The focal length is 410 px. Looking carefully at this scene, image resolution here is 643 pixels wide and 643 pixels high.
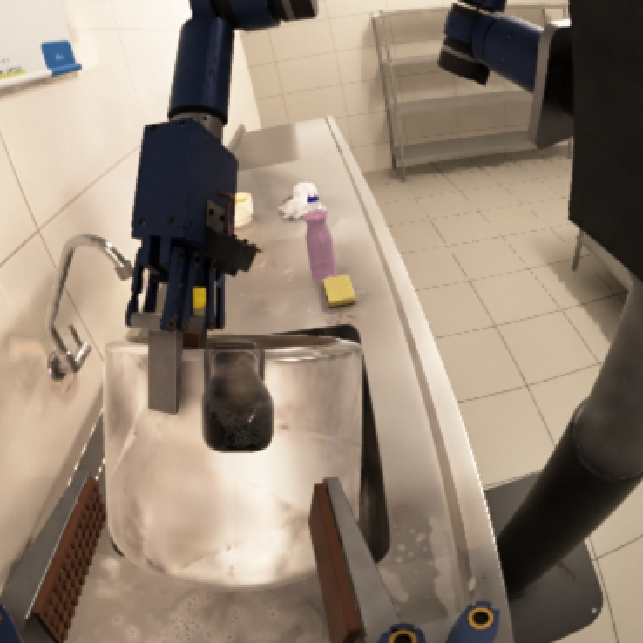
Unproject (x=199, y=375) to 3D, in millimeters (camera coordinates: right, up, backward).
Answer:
(-78, -37, -259)

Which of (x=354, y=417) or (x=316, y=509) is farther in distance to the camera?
(x=354, y=417)

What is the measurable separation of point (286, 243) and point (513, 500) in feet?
3.273

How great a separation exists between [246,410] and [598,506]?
23.60 inches

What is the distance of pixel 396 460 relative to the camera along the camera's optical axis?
1.965ft

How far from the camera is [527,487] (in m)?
1.015

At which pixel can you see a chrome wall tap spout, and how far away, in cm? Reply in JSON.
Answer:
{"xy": [70, 246], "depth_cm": 40.0}

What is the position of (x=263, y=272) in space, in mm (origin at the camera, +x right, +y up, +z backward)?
(-151, 128, -1060)

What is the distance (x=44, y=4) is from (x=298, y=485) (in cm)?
85.9

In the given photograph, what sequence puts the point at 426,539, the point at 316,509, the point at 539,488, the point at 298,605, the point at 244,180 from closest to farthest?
the point at 316,509, the point at 298,605, the point at 426,539, the point at 539,488, the point at 244,180

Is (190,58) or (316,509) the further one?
(190,58)

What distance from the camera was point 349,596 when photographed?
85 millimetres

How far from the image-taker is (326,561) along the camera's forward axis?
0.101 metres

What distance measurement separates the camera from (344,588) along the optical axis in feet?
0.287

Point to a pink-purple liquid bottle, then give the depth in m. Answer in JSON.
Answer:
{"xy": [324, 250], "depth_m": 0.926}

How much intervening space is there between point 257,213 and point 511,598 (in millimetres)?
1409

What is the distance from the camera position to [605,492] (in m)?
0.442

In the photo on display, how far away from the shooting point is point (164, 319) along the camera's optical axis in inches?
8.93

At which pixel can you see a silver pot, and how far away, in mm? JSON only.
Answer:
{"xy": [178, 494], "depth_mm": 260}

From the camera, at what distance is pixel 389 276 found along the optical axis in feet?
3.167
